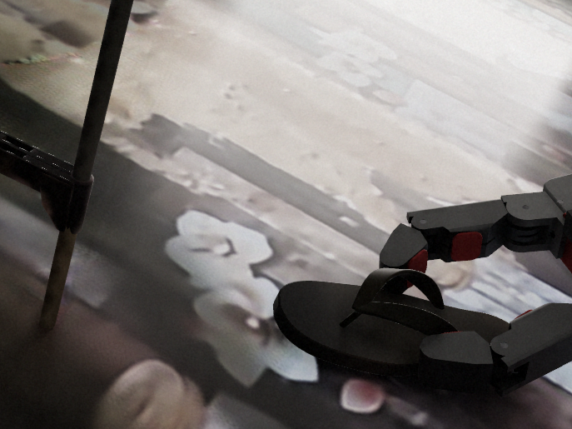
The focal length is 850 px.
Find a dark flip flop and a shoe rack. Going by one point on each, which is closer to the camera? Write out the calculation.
Dark flip flop: pixel (309, 315), depth ≈ 69.6 cm
Shoe rack: pixel (7, 156), depth ≈ 53.3 cm
Depths: 53.3 < 69.6
Answer: shoe rack
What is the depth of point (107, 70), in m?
0.483
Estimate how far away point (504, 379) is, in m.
0.686
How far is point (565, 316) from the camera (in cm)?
68.5
